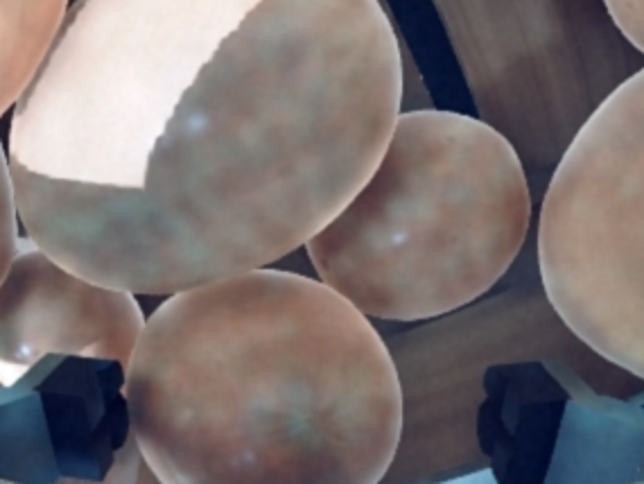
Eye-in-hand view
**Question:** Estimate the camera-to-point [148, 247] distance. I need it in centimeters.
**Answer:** 6.4

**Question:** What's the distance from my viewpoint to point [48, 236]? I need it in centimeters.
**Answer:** 7.0

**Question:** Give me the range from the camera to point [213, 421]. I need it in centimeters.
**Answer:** 6.7

